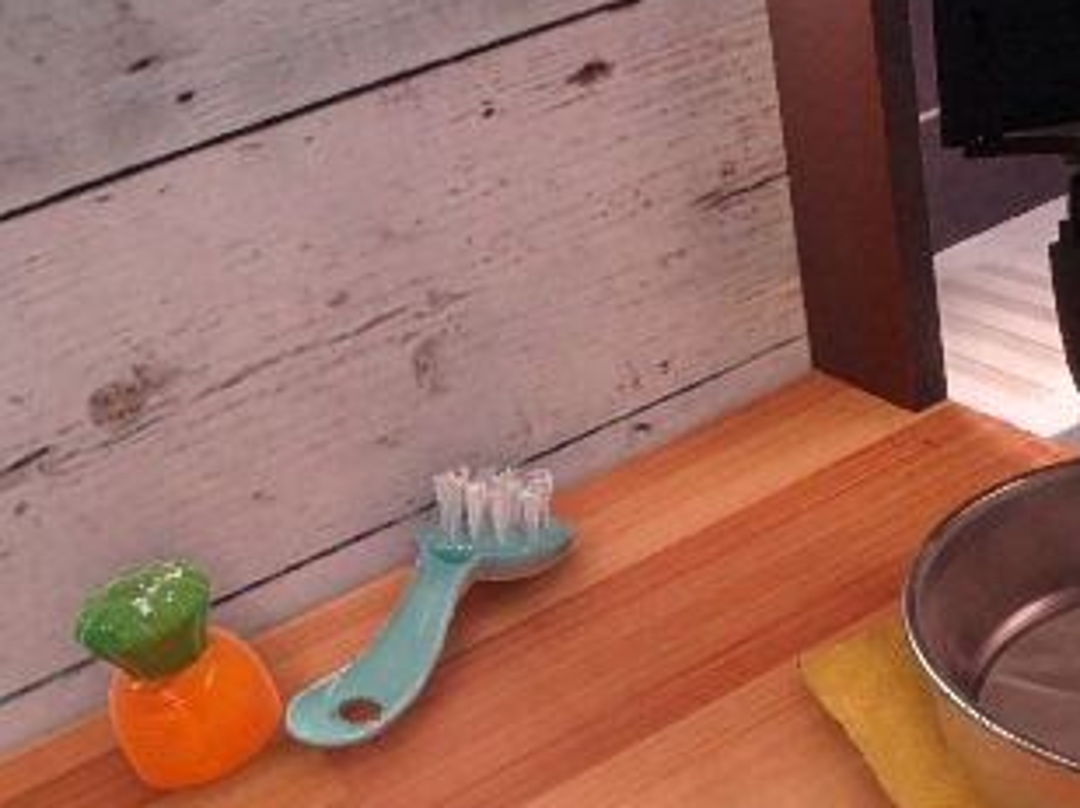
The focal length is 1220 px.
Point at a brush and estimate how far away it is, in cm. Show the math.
Location: (449, 557)
Endpoints: (286, 727), (548, 470)
Size in pixels = sqrt((548 - 286)^2 + (727 - 470)^2) = 367 px
True size ≈ 9.2 cm
Depth = focal length * true size / size in pixels = 1220 * 9.2 / 367 = 30.6 cm
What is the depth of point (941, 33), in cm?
19.5
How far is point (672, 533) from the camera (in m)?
0.32
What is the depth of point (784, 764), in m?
0.24
